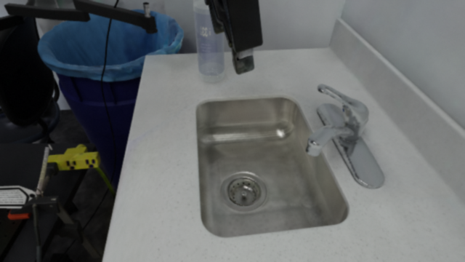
The real-world width of the sink drain strainer at pixel (244,196) is close to 82 mm.
In camera coordinates, the faucet base plate at pixel (354,152) has a depth of 557 mm.
Out of the chrome faucet spout at pixel (324,138) and the faucet lever handle at pixel (358,119), closest to the camera is the chrome faucet spout.
The distance from the camera to the sink drain strainer at pixel (244,196) comes out to 696 mm.
